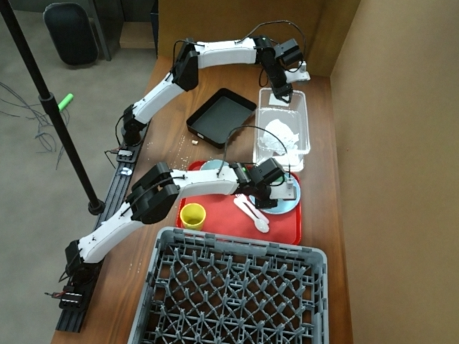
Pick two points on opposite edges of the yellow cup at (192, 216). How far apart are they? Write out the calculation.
Physical size ≈ 7.9 cm
Edges: (180, 214), (204, 218)
Size in the image = √((204 − 180)² + (218 − 214)²) = 24 px
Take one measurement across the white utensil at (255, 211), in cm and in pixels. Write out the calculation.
Physical size ≈ 13.7 cm
Edges: (240, 196), (267, 223)
Size in the image = √((267 − 240)² + (223 − 196)²) = 38 px
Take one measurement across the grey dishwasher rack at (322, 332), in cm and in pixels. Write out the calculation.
Physical size ≈ 51.6 cm
Edges: (143, 285), (327, 285)
Size in the image = 327 − 143 = 184 px
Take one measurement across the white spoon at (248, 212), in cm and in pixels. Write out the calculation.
Physical size ≈ 16.0 cm
Edges: (234, 198), (267, 231)
Size in the image = √((267 − 234)² + (231 − 198)²) = 47 px
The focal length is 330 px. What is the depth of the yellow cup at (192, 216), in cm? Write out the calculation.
Depth = focal length × physical size ÷ size in the image = 330 × 7.9 ÷ 24 = 108.6 cm
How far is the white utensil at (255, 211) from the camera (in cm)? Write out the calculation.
Depth = focal length × physical size ÷ size in the image = 330 × 13.7 ÷ 38 = 119.0 cm
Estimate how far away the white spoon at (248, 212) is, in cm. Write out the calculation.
Depth = focal length × physical size ÷ size in the image = 330 × 16.0 ÷ 47 = 112.3 cm
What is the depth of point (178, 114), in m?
1.350
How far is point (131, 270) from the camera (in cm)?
98.1
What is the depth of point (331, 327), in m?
0.924
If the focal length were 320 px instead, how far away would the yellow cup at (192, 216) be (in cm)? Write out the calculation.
Depth = focal length × physical size ÷ size in the image = 320 × 7.9 ÷ 24 = 105.3 cm
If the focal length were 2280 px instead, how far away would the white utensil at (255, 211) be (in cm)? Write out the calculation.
Depth = focal length × physical size ÷ size in the image = 2280 × 13.7 ÷ 38 = 822.0 cm
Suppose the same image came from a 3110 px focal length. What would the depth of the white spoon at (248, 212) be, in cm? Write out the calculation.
Depth = focal length × physical size ÷ size in the image = 3110 × 16.0 ÷ 47 = 1058.7 cm
